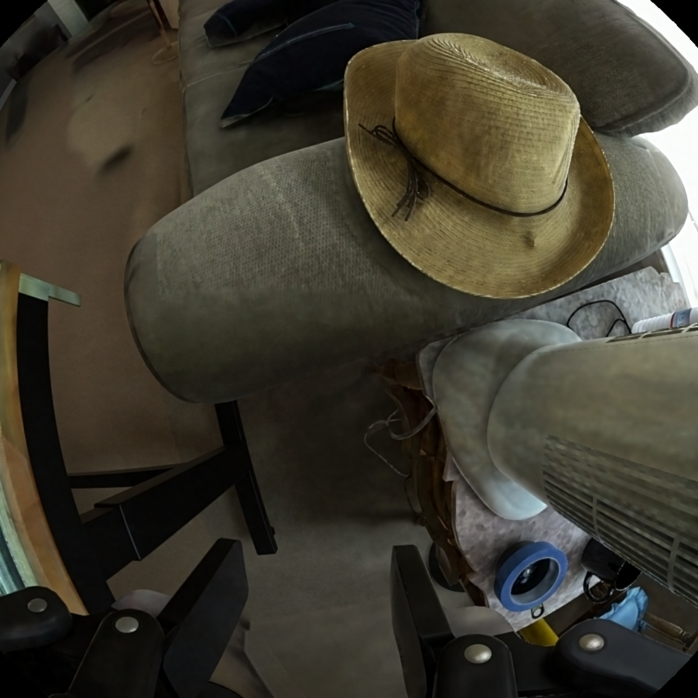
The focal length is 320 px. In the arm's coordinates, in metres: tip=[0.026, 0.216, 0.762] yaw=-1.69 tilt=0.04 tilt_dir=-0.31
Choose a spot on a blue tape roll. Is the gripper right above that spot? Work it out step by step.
Blue tape roll: pixel (529, 557)
Where the gripper would land: (343, 399)
Error right in the image ≈ 0.239 m
Error up in the image ≈ -0.176 m
Image right, in the arm's axes = (cos(yaw), sin(yaw)) = (cos(-1.69), sin(-1.69)) = (-0.119, -0.993)
Image up, in the arm's axes = (-sin(yaw), cos(yaw)) = (0.993, -0.119)
Move = error right × image right + error up × image up = 0.239 × (-0.119, -0.993) + (-0.176) × (0.993, -0.119) = (-0.203, -0.216) m
New position = tip + move = (0.026, 0.216) + (-0.203, -0.216) = (-0.177, 0.000) m
Length of the move = √((-0.203)² + (-0.216)²) = 0.296 m
Lined up (within 0.02 m)? 0.296 ≥ 0.02, so no
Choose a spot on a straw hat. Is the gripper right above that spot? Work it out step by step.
Straw hat: pixel (469, 172)
Where the gripper would land: (343, 399)
Error right in the image ≈ 0.098 m
Error up in the image ≈ 0.204 m
Image right, in the arm's axes = (cos(yaw), sin(yaw)) = (cos(-1.69), sin(-1.69)) = (-0.119, -0.993)
Image up, in the arm's axes = (-sin(yaw), cos(yaw)) = (0.993, -0.119)
Move = error right × image right + error up × image up = 0.098 × (-0.119, -0.993) + 0.204 × (0.993, -0.119) = (0.191, -0.122) m
New position = tip + move = (0.026, 0.216) + (0.191, -0.122) = (0.217, 0.094) m
Length of the move = √(0.191² + (-0.122)²) = 0.227 m
Lined up (within 0.02 m)? 0.227 ≥ 0.02, so no
